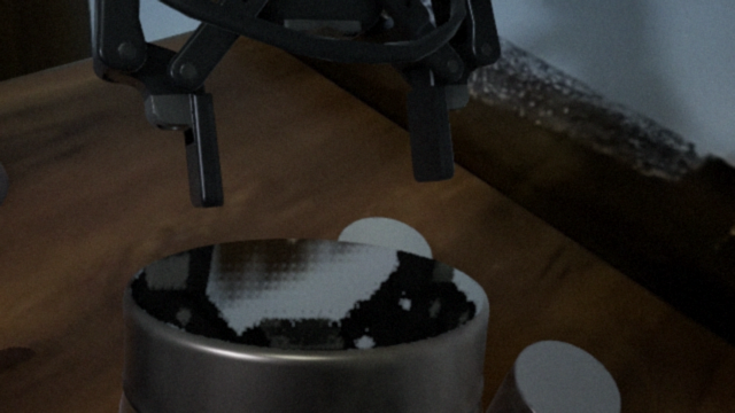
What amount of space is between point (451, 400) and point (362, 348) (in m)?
0.021

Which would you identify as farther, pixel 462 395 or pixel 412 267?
pixel 412 267

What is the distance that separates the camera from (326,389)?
92 millimetres

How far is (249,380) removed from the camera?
3.62 inches

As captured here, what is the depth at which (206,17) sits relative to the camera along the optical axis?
140 millimetres

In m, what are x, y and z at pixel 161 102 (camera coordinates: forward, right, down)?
(0.201, -0.066, -0.034)

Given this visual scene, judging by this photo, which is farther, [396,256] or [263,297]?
[396,256]

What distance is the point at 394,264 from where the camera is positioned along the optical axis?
140mm

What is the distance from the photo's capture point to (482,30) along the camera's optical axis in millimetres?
252

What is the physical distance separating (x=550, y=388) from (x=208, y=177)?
0.951ft

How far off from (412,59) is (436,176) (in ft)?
0.281

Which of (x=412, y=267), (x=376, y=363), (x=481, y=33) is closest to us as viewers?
(x=376, y=363)

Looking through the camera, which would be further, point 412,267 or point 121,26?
point 121,26

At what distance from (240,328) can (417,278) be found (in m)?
0.045

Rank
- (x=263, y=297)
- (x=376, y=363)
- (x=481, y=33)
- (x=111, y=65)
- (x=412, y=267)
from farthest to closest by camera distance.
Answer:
(x=481, y=33), (x=111, y=65), (x=412, y=267), (x=263, y=297), (x=376, y=363)

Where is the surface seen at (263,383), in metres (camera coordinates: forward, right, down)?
(0.092, -0.015, 0.026)

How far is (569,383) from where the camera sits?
40.7 cm

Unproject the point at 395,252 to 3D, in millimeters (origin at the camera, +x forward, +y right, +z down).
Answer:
(150, 7, 11)

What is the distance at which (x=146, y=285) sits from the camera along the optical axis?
0.381 ft

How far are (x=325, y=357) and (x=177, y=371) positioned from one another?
24 mm

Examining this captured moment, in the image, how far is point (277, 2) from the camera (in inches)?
8.47

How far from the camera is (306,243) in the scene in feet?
0.504

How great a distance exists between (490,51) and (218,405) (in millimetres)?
198
